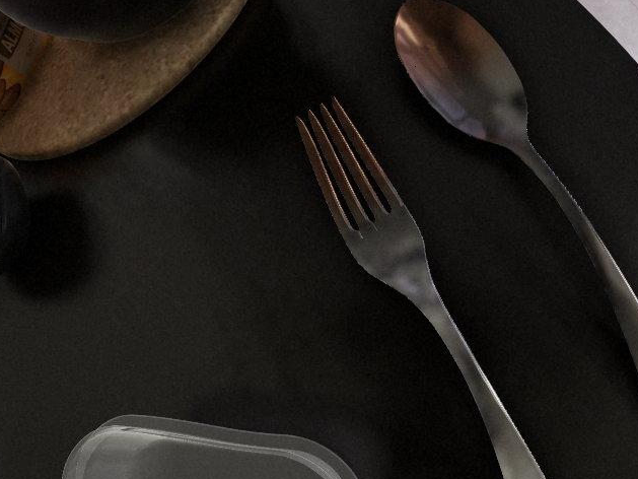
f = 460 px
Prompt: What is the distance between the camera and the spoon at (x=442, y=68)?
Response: 14.6 cm

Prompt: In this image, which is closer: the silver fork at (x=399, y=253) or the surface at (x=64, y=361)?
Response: the silver fork at (x=399, y=253)

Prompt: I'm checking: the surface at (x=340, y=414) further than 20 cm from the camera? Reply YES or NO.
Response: NO

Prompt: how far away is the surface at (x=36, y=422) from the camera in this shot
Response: 15.4 cm

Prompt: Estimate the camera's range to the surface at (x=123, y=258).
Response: 16.0 cm

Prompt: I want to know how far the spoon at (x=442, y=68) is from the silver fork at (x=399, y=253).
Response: 6.6 cm

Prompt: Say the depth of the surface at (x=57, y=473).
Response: 14.7 cm

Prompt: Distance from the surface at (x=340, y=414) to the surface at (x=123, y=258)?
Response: 9.5 cm

